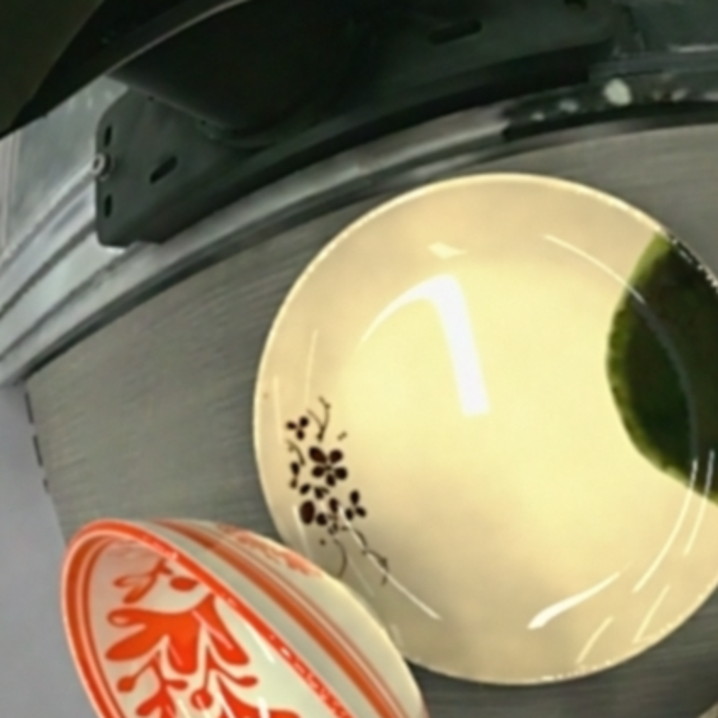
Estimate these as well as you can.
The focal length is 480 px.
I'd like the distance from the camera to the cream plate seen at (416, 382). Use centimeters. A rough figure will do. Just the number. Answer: 14
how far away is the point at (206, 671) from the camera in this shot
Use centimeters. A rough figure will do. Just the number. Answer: 13
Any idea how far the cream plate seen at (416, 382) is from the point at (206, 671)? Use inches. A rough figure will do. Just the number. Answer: 5
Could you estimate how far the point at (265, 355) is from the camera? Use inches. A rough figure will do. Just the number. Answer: 6
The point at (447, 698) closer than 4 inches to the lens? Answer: no
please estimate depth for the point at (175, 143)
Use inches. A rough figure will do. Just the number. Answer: 6
